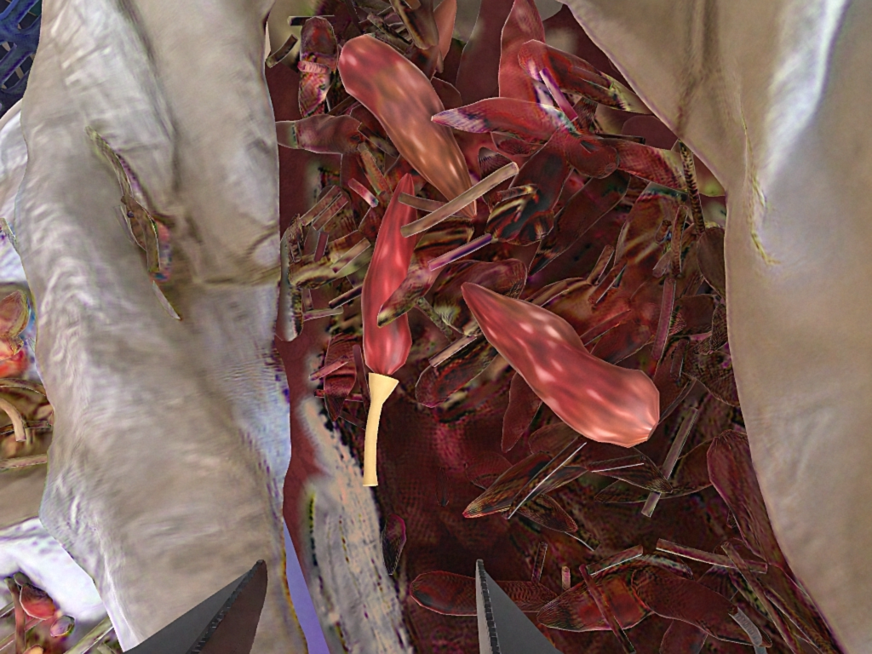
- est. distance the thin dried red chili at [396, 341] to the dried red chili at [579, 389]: 64 mm
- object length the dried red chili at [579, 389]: 68 mm
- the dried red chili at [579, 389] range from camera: 215 mm
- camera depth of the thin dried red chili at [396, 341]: 246 mm
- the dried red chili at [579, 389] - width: 22 mm
